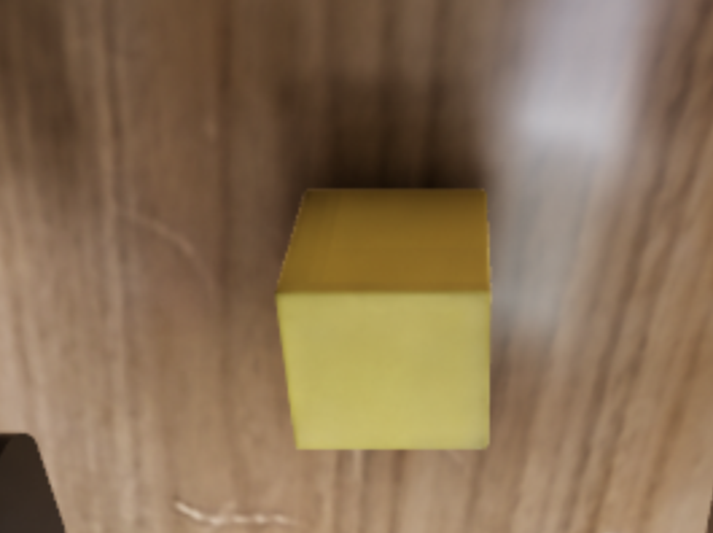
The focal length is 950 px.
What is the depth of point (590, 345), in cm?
15.1
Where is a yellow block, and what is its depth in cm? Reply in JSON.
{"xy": [410, 278], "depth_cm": 11.5}
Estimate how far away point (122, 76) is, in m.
0.126
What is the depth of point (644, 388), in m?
0.156
